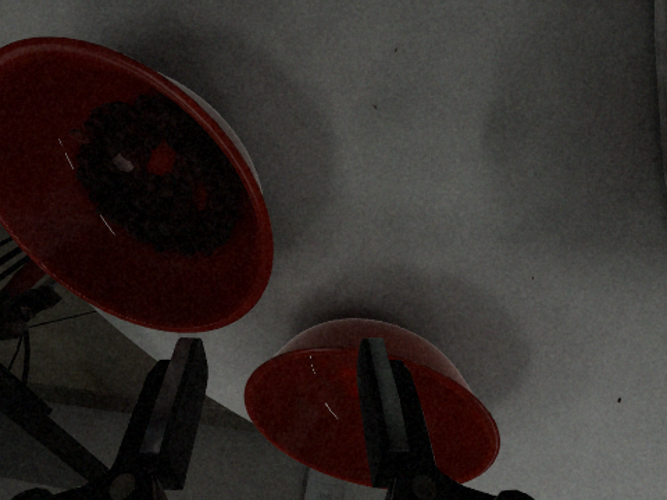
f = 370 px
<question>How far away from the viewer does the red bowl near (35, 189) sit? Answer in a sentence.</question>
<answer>Its depth is about 0.200 meters.</answer>
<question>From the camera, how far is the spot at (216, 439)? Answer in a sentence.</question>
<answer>I'd say 1.755 meters.</answer>
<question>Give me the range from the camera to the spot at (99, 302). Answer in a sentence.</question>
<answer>I'd estimate 0.221 meters.</answer>
